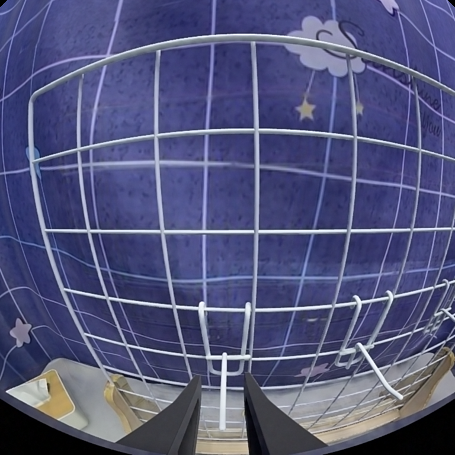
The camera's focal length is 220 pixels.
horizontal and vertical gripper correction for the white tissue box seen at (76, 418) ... 10.2 in left, then 9.9 in down
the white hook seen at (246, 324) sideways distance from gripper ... 0.6 in right
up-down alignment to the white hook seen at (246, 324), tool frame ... 1.1 in up
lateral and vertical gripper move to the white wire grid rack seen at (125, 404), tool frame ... 4.9 in left, then 5.5 in down
